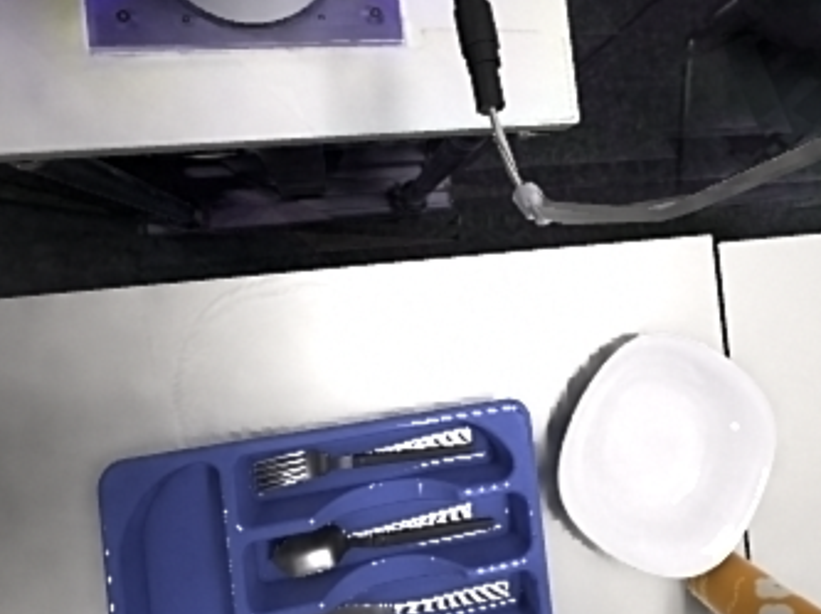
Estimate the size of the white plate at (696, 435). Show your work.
True size ≈ 21.3 cm
Opposite edges: (616, 558), (719, 352)
Size in the image = √((719 − 616)² + (558 − 352)²) = 230 px
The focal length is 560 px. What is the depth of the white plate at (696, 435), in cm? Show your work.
Depth = focal length × true size / size in the image = 560 × 21.3 / 230 = 51.9 cm
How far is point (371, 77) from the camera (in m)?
0.498
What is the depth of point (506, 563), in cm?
47.9
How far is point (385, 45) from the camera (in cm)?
50.1
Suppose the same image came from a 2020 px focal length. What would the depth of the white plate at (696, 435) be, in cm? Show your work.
Depth = focal length × true size / size in the image = 2020 × 21.3 / 230 = 187.1 cm
